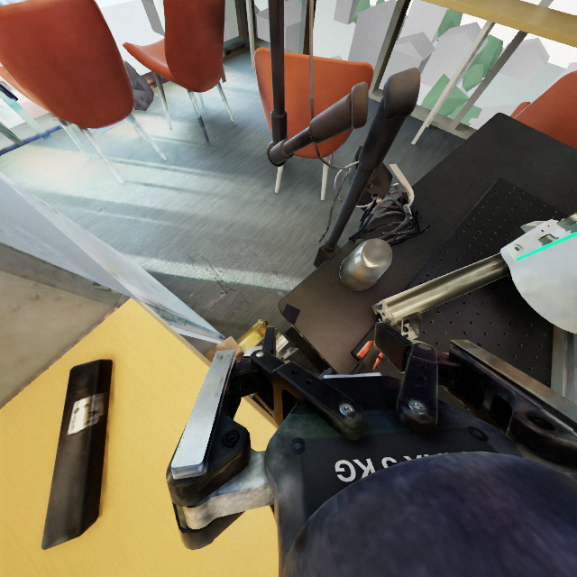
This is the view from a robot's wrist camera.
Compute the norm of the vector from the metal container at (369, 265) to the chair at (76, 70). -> about 171.4 cm
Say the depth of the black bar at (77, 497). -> about 21.8 cm
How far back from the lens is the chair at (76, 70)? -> about 90.0 cm
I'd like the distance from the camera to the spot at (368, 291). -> about 33.3 cm
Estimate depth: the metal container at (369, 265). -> about 28.5 cm
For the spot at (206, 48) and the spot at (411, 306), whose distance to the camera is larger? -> the spot at (206, 48)
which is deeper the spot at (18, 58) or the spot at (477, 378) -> the spot at (18, 58)
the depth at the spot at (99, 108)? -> about 106.3 cm
